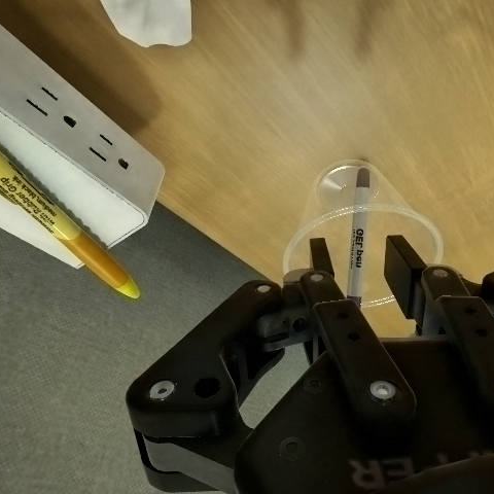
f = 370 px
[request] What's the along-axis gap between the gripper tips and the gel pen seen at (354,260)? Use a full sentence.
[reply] For the fingertips to be even with the gel pen seen at (354,260), the arm must advance 7.4cm.
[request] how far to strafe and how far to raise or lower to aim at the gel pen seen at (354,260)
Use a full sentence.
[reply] To center the gel pen seen at (354,260) on the tool axis, the gripper moves 1.6cm right and 3.9cm down.
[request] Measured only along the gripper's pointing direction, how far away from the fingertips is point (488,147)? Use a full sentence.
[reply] Along the gripper's pointing direction, point (488,147) lies ahead of the fingertips by 10.5cm.
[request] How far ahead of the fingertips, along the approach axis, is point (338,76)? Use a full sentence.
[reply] The approach depth from the fingertips to point (338,76) is about 8.5cm.
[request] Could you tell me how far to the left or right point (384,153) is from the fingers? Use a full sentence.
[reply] The arm's lateral step to align the jaws with point (384,153) is 3.8cm right.
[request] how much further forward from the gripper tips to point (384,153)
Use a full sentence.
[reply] In the gripper's forward direction, the gap from the tips to point (384,153) measures 10.7cm.
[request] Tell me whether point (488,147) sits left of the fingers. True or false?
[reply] False.
